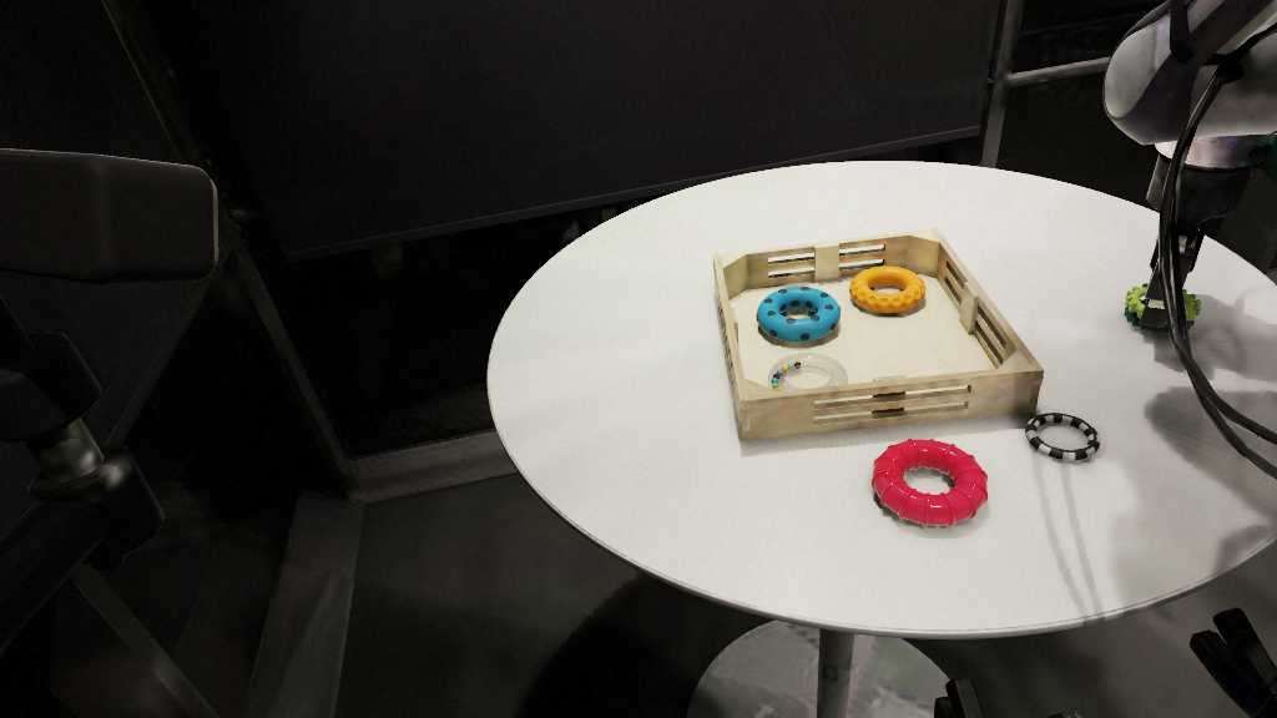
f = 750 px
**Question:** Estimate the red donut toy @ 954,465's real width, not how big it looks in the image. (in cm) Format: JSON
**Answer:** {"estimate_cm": 9.3}

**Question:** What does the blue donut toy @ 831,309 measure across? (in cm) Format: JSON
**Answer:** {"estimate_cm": 9.7}

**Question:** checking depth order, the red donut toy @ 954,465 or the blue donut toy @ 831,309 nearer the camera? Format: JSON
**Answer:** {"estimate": "red donut toy"}

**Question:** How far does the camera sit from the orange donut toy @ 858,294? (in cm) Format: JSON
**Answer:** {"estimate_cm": 89.7}

